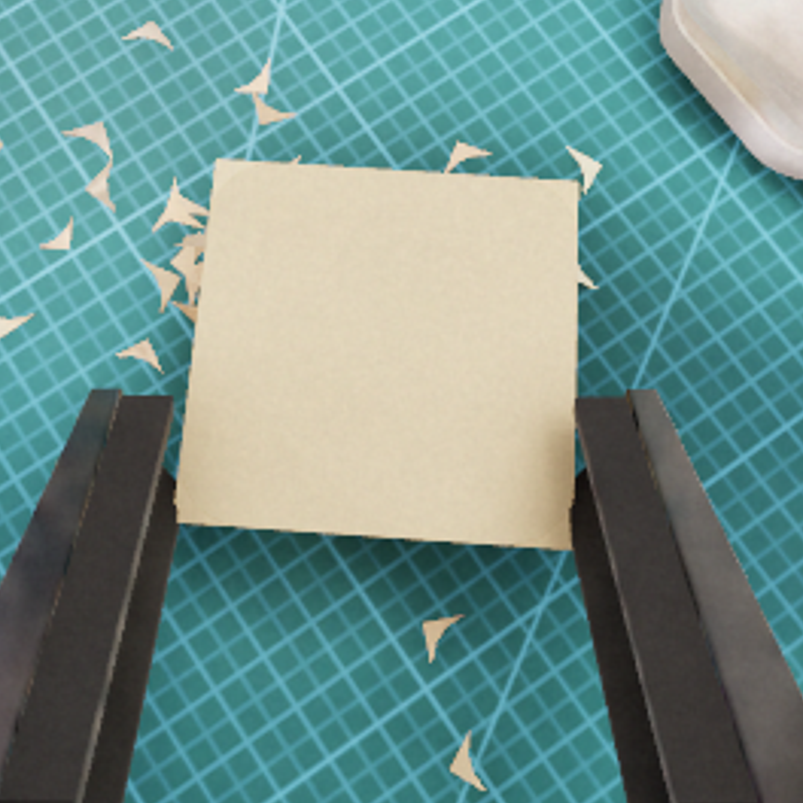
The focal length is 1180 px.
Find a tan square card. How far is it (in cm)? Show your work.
Pixel: (360, 421)
Endpoints: (194, 342), (574, 365)
Apparent span = √((574 − 194)² + (365 − 342)²) = 381 px
Physical span ≈ 5.9 cm
Depth = focal length × physical span ÷ apparent span = 1180 × 5.9 ÷ 381 = 18.3 cm
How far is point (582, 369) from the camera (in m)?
0.215
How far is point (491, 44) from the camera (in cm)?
23.2
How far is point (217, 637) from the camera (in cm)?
20.3
